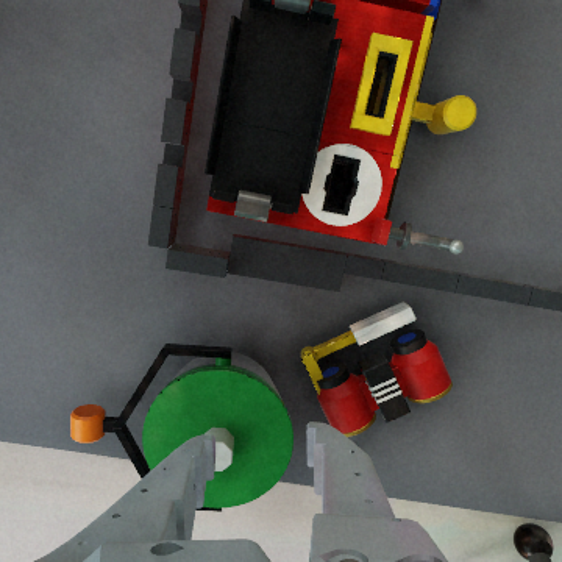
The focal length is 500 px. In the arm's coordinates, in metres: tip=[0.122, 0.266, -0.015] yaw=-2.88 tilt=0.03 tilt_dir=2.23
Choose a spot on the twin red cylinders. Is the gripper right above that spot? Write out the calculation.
Twin red cylinders: pixel (342, 400)
Going straight down, the gripper lands at: (266, 348)
Error right in the picture ≈ 0.031 m
Error up in the picture ≈ -0.015 m
Picture right, in the arm's axes = (cos(yaw), sin(yaw)) = (cos(-2.88), sin(-2.88)) = (-0.966, -0.259)
Picture up, in the arm's axes = (-sin(yaw), cos(yaw)) = (0.259, -0.966)
Move = error right × picture right + error up × picture up = 0.031 × (-0.966, -0.259) + (-0.015) × (0.259, -0.966) = (-0.034, 0.006) m
Target = tip + move = (0.122, 0.266) + (-0.034, 0.006) = (0.088, 0.272) m
Length of the move = √((-0.034)² + 0.006²) = 0.035 m
Lined up (within 0.02 m)? 0.035 ≥ 0.02, so no
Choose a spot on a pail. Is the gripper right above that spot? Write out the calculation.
Pail: pixel (94, 416)
Going straight down, the gripper lands at: (266, 348)
Error right in the picture ≈ -0.067 m
Error up in the picture ≈ -0.016 m
Picture right, in the arm's axes = (cos(yaw), sin(yaw)) = (cos(-2.88), sin(-2.88)) = (-0.966, -0.259)
Picture up, in the arm's axes = (-sin(yaw), cos(yaw)) = (0.259, -0.966)
Move = error right × picture right + error up × picture up = -0.067 × (-0.966, -0.259) + (-0.016) × (0.259, -0.966) = (0.061, 0.033) m
Target = tip + move = (0.122, 0.266) + (0.061, 0.033) = (0.183, 0.299) m
Length of the move = √(0.061² + 0.033²) = 0.069 m
Lined up (within 0.02 m)? 0.069 ≥ 0.02, so no
